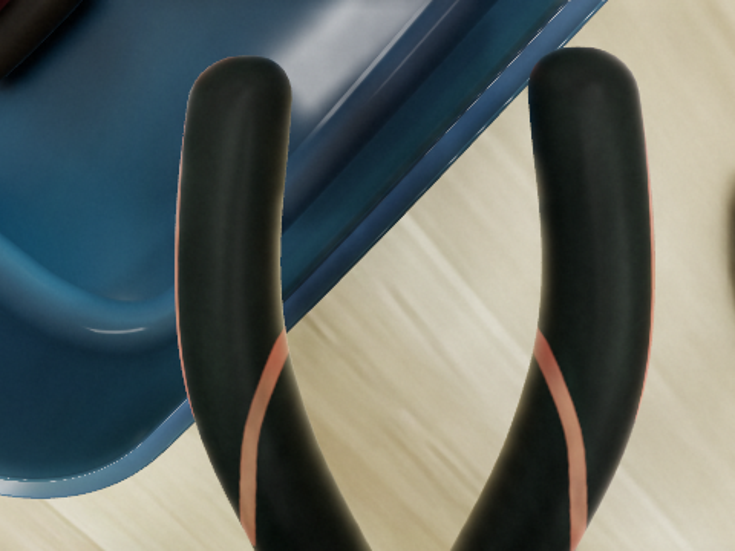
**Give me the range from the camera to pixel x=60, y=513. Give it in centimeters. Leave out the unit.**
22.4

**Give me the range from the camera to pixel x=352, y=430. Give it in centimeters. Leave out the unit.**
20.9

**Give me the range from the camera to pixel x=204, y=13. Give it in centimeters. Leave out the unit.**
16.4

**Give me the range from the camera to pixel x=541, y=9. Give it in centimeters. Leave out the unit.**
11.5

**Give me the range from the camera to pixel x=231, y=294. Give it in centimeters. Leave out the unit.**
6.9

